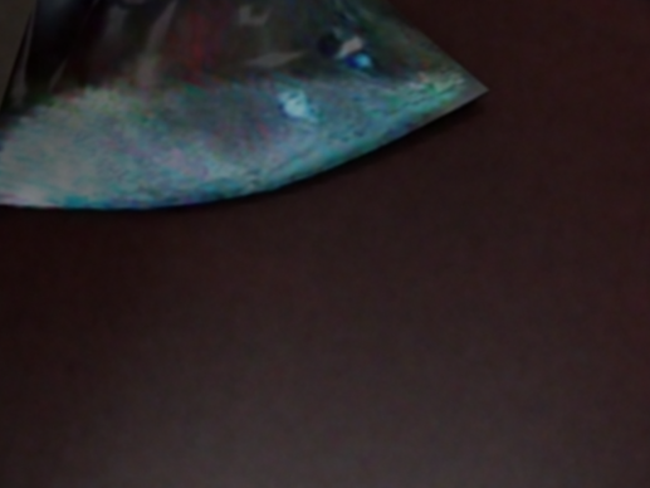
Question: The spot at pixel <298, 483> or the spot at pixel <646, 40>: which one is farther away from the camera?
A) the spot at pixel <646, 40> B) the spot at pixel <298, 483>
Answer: A

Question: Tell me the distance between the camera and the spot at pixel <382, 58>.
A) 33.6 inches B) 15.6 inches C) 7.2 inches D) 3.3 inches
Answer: B

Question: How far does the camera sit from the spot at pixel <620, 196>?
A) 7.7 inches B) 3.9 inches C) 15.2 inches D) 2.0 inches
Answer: C

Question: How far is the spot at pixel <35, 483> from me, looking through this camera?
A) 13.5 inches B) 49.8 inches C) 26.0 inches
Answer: A

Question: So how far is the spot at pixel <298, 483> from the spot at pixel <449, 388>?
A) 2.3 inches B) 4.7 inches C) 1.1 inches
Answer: C

